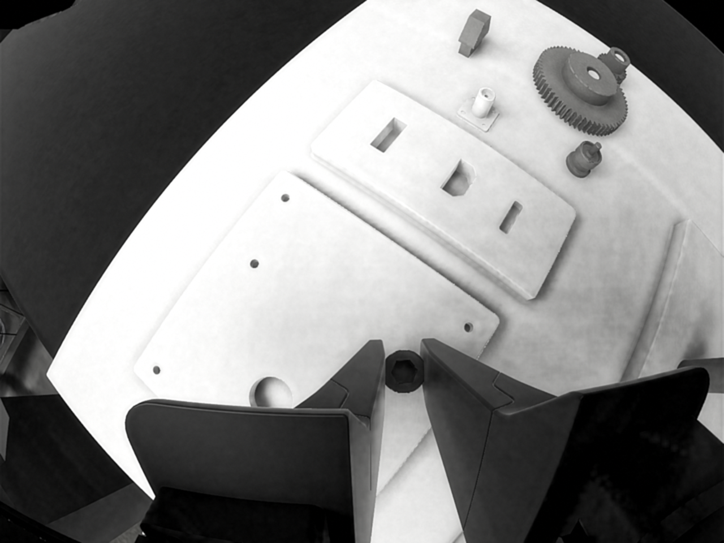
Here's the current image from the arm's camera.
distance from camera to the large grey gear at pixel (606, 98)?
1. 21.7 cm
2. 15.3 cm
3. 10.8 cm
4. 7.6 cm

2.

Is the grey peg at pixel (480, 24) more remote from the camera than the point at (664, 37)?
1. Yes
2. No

2.

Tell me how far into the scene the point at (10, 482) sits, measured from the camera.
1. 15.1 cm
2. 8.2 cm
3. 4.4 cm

1.

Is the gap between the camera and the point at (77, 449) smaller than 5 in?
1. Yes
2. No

2.

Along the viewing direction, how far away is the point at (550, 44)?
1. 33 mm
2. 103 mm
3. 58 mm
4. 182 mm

4.

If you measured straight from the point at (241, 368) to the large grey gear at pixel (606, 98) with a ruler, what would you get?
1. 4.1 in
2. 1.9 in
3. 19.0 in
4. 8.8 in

4.

